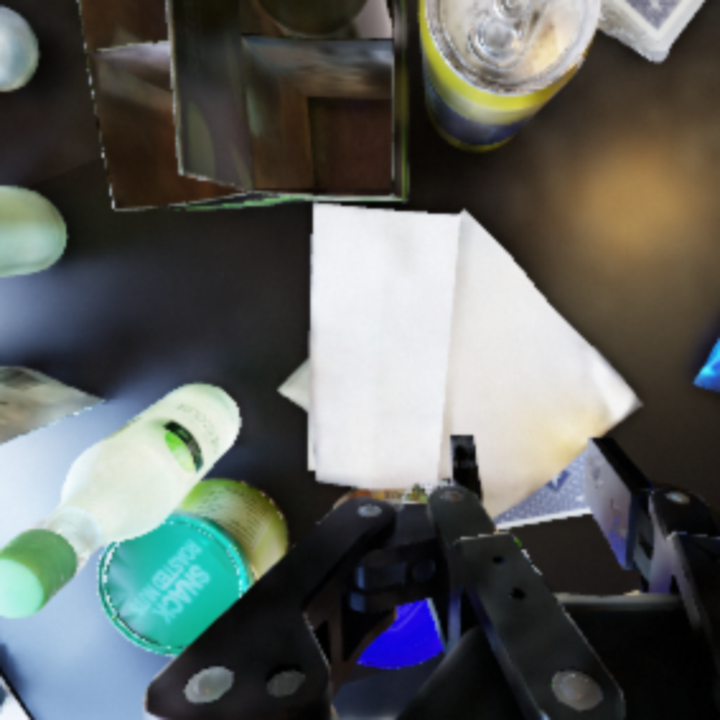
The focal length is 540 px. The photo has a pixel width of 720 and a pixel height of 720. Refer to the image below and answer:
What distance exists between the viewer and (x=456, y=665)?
0.080 metres

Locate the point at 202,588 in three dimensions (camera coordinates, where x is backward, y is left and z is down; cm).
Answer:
(-32.4, 8.3, 12.7)

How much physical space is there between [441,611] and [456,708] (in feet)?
0.151

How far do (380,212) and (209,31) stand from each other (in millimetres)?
147

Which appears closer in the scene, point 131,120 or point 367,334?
point 131,120

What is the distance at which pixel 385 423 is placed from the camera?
339mm

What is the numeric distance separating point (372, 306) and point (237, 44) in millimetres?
156

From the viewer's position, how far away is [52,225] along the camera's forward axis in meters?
0.332

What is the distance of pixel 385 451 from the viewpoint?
345mm

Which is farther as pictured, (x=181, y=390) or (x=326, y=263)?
(x=181, y=390)

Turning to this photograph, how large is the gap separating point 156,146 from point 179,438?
5.51 inches

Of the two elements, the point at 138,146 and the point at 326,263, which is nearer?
the point at 138,146

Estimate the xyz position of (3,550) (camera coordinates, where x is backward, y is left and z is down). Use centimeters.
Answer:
(-21.2, 12.0, 6.5)

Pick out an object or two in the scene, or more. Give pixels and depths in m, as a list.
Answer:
- white napkin [380,393]: 0.334 m
- drink carrier [161,110]: 0.265 m

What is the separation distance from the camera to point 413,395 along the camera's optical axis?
33.4 centimetres

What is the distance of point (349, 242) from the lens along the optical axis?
1.035ft

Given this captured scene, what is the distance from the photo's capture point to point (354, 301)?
0.322 m

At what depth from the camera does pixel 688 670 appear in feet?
0.240
